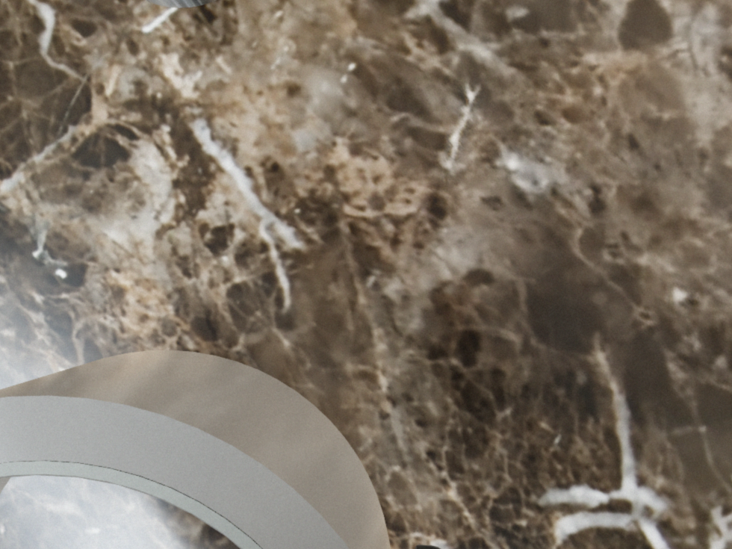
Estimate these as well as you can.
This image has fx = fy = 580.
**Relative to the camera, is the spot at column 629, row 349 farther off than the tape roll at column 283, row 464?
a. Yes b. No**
a. Yes

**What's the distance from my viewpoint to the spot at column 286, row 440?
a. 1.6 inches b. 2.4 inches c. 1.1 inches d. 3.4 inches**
d. 3.4 inches

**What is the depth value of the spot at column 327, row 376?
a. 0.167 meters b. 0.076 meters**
a. 0.167 meters

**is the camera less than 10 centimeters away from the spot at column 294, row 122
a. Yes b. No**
b. No

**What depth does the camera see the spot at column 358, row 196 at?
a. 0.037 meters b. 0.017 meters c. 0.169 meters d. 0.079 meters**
c. 0.169 meters

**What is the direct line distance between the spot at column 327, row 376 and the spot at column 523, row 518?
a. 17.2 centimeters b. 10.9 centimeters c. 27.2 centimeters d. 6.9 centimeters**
d. 6.9 centimeters

